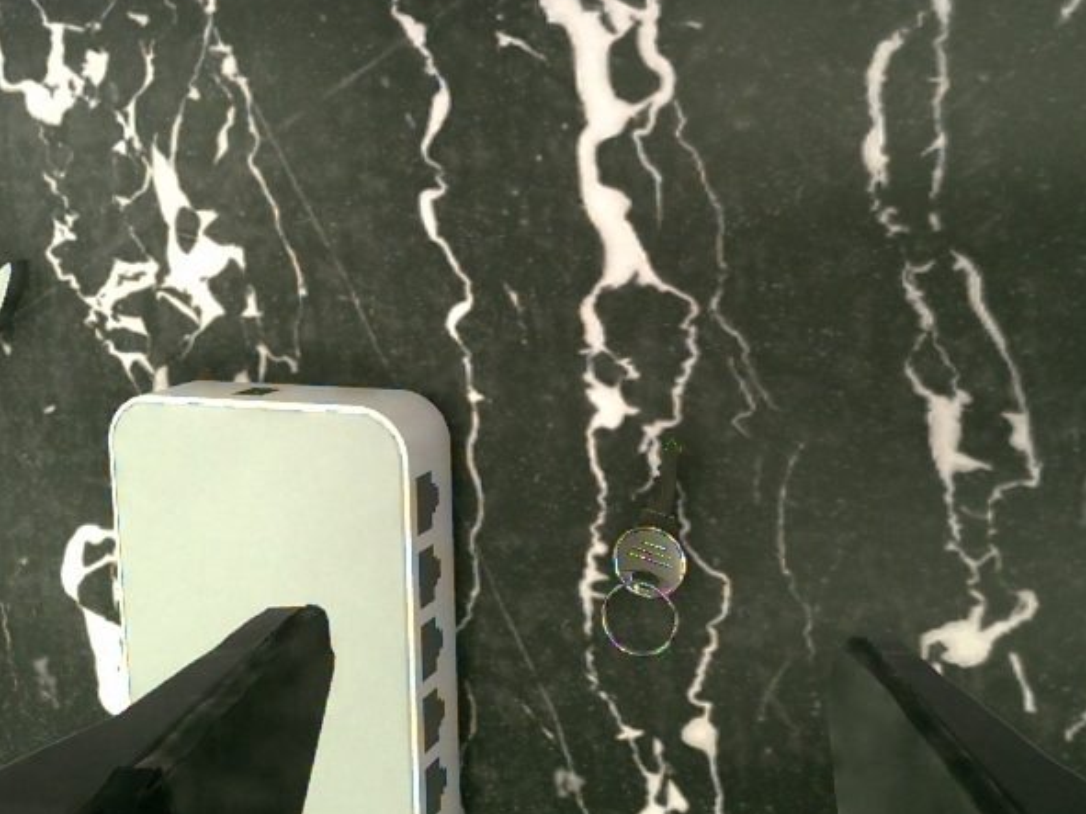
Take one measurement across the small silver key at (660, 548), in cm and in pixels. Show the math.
Physical span ~ 1.4 cm
Edges: (617, 542), (685, 552)
Span in the image = sqrt((685 - 617)**2 + (552 - 542)**2) = 69 px
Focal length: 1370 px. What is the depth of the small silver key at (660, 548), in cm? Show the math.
Depth = focal length * physical span / span in the image = 1370 * 1.4 / 69 = 27.8 cm
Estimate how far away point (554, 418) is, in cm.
27.8
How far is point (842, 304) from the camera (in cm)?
25.4
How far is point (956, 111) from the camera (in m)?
0.242
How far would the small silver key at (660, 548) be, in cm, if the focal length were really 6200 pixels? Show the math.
Depth = focal length * physical span / span in the image = 6200 * 1.4 / 69 = 125.8 cm
